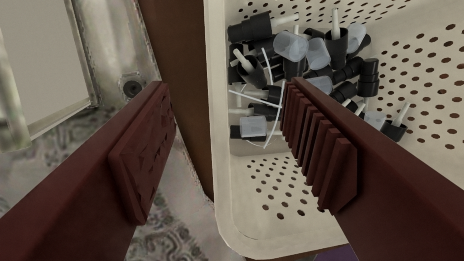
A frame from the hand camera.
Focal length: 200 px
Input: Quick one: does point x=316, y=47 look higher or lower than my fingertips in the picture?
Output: higher
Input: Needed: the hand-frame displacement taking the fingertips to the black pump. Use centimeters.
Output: right by 2.9 cm, up by 2.4 cm, forward by 8.8 cm
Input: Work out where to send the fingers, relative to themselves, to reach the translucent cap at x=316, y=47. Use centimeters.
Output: right by 7.6 cm, up by 0.6 cm, forward by 10.1 cm
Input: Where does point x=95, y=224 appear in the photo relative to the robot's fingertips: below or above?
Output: below
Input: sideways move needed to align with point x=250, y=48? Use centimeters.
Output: right by 2.2 cm
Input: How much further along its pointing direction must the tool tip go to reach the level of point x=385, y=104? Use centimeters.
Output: around 10.2 cm
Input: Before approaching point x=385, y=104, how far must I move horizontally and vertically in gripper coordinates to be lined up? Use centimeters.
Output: right by 15.7 cm, down by 4.7 cm
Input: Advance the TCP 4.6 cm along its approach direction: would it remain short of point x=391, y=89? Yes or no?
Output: yes
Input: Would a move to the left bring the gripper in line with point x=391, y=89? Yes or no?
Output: no
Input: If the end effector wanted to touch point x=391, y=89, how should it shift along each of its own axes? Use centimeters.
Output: right by 15.8 cm, down by 3.2 cm, forward by 10.3 cm
